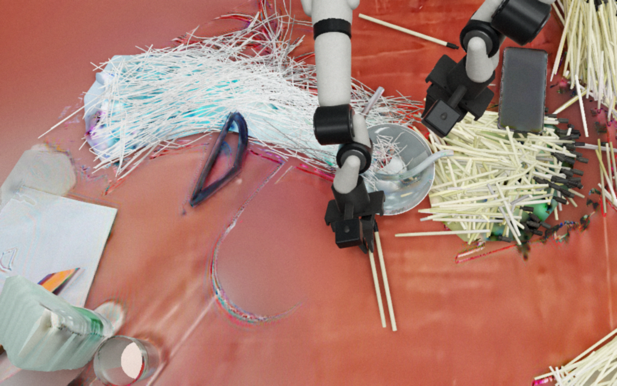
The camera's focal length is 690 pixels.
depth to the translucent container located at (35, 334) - 108 centimetres
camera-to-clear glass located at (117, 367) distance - 126 centimetres
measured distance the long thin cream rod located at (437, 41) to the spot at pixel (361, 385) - 66 centimetres
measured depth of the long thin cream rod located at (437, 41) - 133 centimetres
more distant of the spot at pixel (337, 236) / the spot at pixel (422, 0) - the spot at pixel (422, 0)
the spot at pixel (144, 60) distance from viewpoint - 137 centimetres
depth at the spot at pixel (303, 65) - 134 centimetres
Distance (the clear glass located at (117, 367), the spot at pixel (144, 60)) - 59 centimetres
